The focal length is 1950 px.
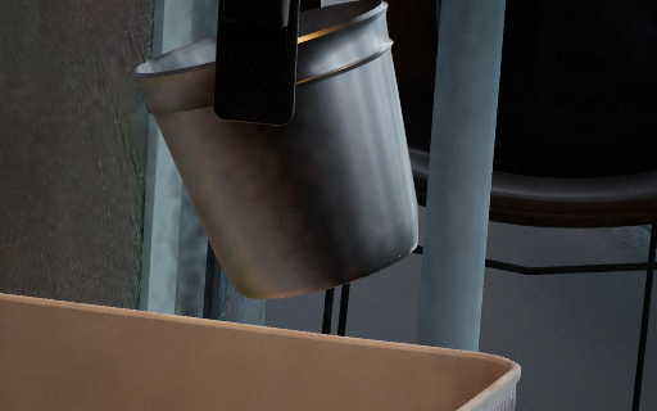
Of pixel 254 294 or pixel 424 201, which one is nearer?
pixel 254 294

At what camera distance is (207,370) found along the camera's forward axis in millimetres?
798

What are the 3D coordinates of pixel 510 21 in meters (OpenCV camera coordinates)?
(0.210, -0.213, 2.254)

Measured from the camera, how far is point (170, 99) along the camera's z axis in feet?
1.782

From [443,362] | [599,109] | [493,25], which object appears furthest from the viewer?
[599,109]

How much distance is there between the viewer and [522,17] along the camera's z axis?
2.250 m

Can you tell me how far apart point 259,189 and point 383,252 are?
1.61 inches

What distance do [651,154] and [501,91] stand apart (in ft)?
0.650

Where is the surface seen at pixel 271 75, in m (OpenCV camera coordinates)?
(-0.015, -0.035, 0.521)

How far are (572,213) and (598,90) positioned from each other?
20.2 cm

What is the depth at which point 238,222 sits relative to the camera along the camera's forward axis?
548 millimetres

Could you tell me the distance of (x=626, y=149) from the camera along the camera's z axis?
7.554 ft

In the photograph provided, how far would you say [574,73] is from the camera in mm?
2259

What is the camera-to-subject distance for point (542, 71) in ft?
7.413

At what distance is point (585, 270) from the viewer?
2.148 meters

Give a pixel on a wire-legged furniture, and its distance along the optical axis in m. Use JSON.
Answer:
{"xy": [549, 211], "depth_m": 2.131}

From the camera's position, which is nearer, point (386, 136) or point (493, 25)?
point (386, 136)

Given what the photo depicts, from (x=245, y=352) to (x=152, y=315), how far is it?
4.4 cm
